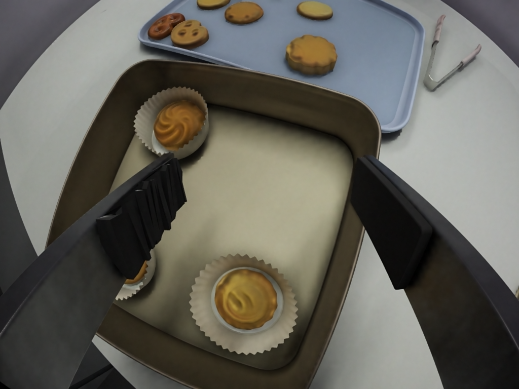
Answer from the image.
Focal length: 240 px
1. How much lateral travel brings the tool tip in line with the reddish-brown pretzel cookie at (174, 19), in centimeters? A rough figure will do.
Left 12 centimeters
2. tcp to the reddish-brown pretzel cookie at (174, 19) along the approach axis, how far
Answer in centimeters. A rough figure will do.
20 centimeters
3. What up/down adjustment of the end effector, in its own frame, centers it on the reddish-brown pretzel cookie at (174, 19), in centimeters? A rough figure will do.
Up 12 centimeters
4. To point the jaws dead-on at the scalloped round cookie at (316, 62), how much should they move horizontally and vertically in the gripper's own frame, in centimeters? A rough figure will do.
Right 4 centimeters, up 6 centimeters
